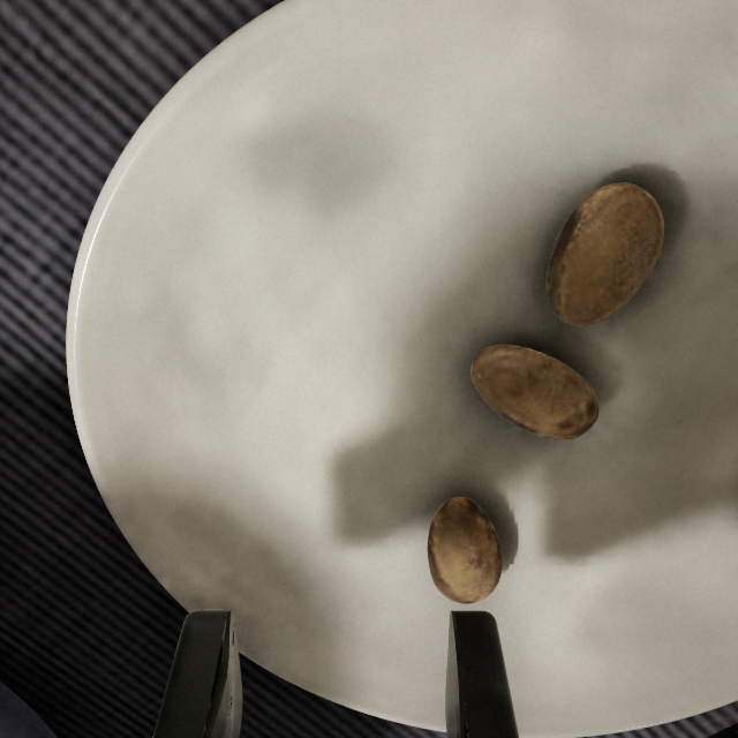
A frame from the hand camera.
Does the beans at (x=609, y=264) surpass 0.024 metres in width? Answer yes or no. no
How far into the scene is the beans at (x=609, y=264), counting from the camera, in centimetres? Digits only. 11.9
